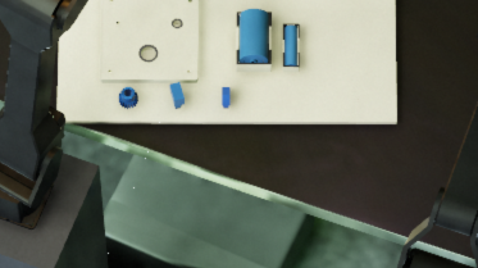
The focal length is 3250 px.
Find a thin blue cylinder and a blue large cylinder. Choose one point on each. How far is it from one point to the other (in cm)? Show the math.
Thin blue cylinder: at (291, 57), depth ≈ 368.4 cm
Blue large cylinder: at (258, 32), depth ≈ 367.8 cm
Gap across the image ≈ 4.7 cm
Depth gap = 368.4 - 367.8 = 0.6 cm
Straight-line distance = sqrt(gap across the image^2 + depth gap^2) = sqrt(4.7^2 + 0.6^2) = 4.7 cm
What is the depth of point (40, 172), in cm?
354.5
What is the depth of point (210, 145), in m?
3.67
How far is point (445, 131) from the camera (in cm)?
366.4
